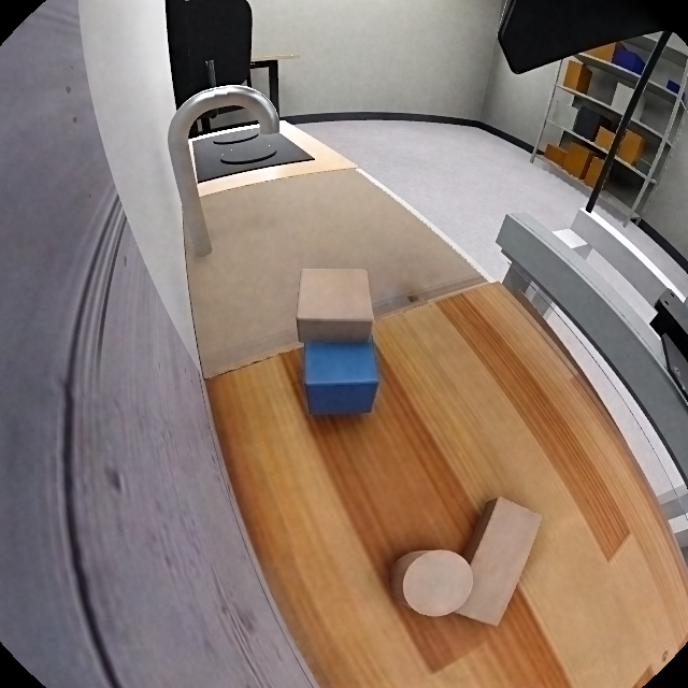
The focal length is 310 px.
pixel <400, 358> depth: 19.0 cm
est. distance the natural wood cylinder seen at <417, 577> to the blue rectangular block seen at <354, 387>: 7.8 cm
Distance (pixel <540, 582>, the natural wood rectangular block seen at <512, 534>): 4.1 cm
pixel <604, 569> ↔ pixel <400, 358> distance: 19.0 cm
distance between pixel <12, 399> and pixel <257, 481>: 13.3 cm
